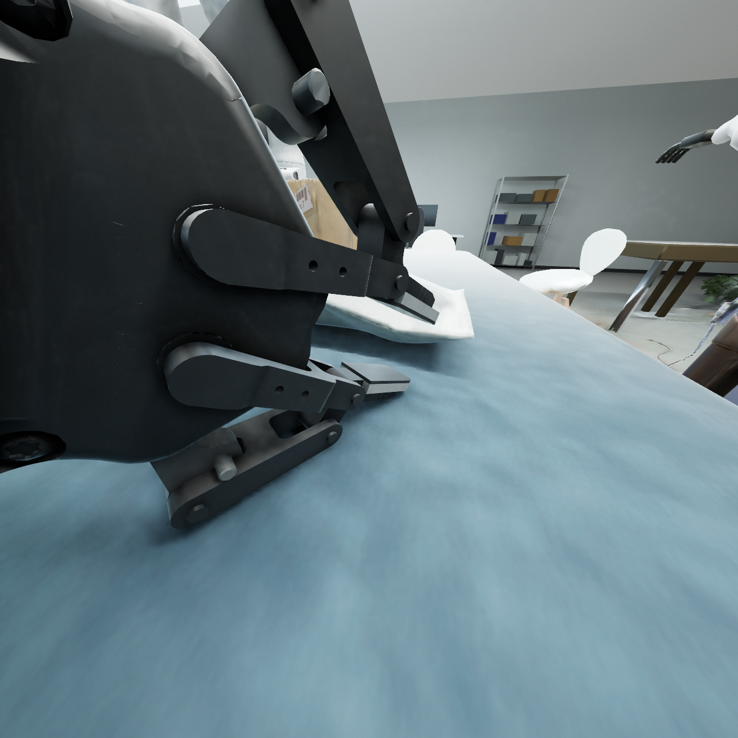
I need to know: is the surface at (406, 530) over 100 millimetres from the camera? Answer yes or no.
No

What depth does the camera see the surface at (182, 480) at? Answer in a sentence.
From the lens, the surface at (182, 480) is about 68 millimetres away.

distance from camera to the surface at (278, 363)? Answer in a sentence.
As far as I can tell, the surface at (278, 363) is 63 millimetres from the camera.

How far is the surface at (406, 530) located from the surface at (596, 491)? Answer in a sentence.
A string stretched from the surface at (406, 530) to the surface at (596, 491) would measure 74 millimetres.

